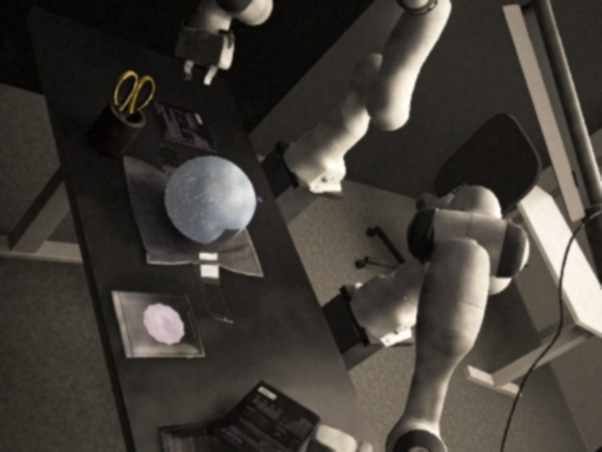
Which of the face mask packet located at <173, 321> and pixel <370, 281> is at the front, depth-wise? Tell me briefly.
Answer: The face mask packet located at <173, 321>, I think.
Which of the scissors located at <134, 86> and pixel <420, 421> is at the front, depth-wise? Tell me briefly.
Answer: Pixel <420, 421>, I think.
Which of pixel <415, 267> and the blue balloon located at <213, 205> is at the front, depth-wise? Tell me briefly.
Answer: The blue balloon located at <213, 205>, I think.
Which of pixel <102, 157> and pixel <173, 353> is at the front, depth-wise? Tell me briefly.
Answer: Pixel <173, 353>, I think.
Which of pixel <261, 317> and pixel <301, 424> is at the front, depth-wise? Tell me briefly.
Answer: Pixel <301, 424>, I think.
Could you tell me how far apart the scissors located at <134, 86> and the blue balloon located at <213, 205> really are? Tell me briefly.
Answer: Somewhere around 0.30 m.
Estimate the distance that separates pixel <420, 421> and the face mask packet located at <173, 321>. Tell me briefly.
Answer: 0.49 m
